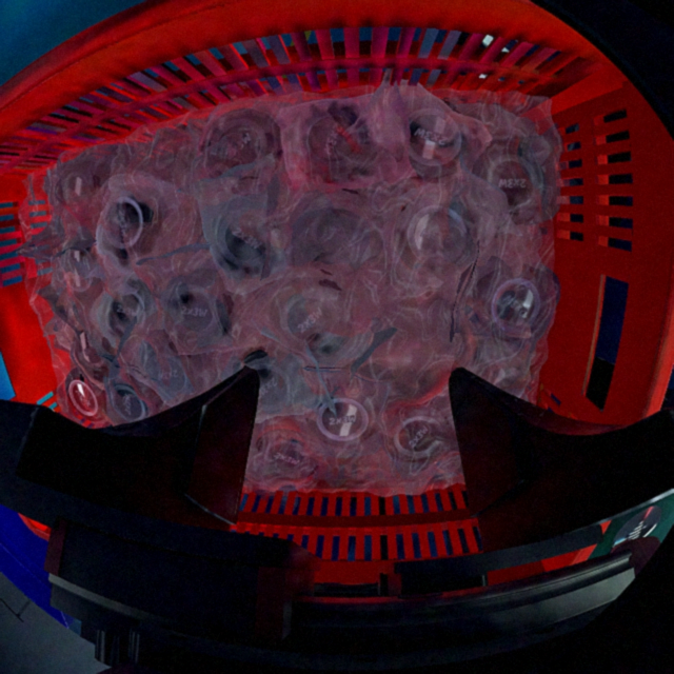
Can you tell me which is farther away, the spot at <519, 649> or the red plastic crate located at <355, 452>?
red plastic crate located at <355, 452>
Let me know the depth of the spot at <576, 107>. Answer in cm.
20.1
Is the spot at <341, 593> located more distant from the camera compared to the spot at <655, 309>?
no
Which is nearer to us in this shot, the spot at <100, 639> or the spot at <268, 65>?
spot at <100, 639>
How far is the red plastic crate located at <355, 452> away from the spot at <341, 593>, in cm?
25.2
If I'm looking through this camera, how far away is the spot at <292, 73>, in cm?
21.0
